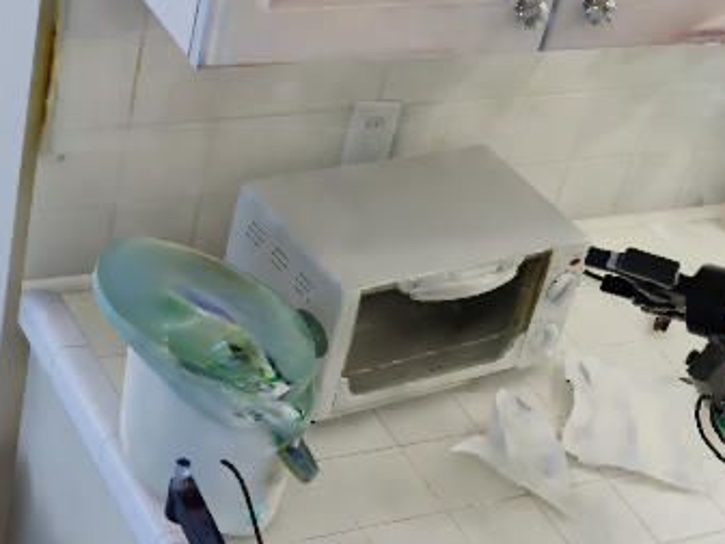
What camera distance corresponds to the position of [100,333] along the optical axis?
2007mm

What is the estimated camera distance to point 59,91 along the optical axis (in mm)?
1901

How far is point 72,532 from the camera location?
203.1cm

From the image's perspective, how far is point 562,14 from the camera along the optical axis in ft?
5.75

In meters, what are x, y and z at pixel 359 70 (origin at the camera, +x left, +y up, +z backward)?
(0.004, 0.243, -2.086)

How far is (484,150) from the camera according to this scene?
215.3 centimetres

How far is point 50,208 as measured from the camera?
6.531ft

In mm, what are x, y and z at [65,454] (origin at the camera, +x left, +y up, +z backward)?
(352, -216, -2020)

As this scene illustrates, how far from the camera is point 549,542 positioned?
6.163 feet

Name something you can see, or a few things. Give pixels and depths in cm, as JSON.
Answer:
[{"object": "crumpled white tissue", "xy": [525, 458], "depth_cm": 196.2}]

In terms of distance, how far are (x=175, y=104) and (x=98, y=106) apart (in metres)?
0.10

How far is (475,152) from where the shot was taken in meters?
2.14
